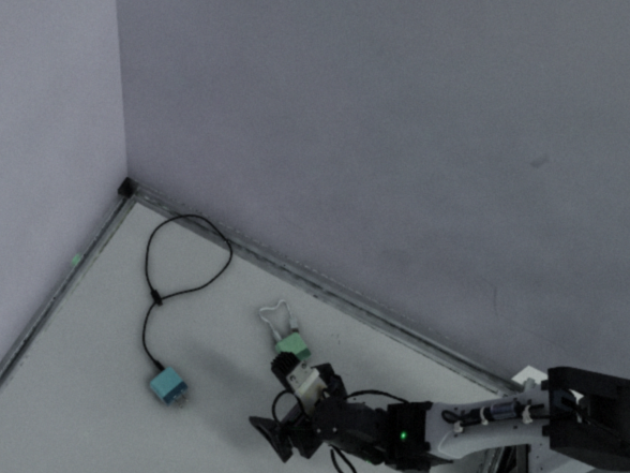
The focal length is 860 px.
### Would you say the blue plug at (174, 388) or the surface at (40, 167) is farther from the camera?
The blue plug at (174, 388)

### At what distance from the camera does the surface at (565, 217) appear in metres? A rough figure will do.
1.06 m

### What is the distance between the blue plug at (174, 388) and the surface at (238, 20), measured point to point in metres? A rough figure will do.
0.59 m

### Which one is less deep in the scene, the surface at (278, 77) or the surface at (58, 395)?
The surface at (278, 77)

### How much distance separates the camera from the surface at (238, 20) in metres? A rough figure will do.
1.02 m

### From where this photo was taken, how far away is the surface at (498, 246) in metres? A rough figure will do.
1.18 m

### Less than 2 m between the lens and the surface at (88, 369)?
Yep

